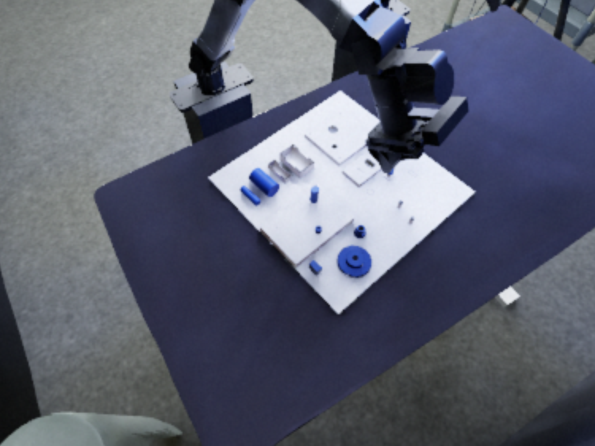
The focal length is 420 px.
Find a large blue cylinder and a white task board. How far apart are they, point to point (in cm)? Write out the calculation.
Large blue cylinder: pixel (261, 183), depth ≈ 83.4 cm
White task board: pixel (392, 230), depth ≈ 80.6 cm
Gap in the image plane ≈ 26.8 cm
Depth gap = 83.4 - 80.6 = 2.8 cm
Distance = √(gap in the image plane² + depth gap²) = √(26.8² + 2.8²) = 26.9 cm
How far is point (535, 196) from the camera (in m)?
0.848
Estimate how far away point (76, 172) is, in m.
2.107
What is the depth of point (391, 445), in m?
1.468
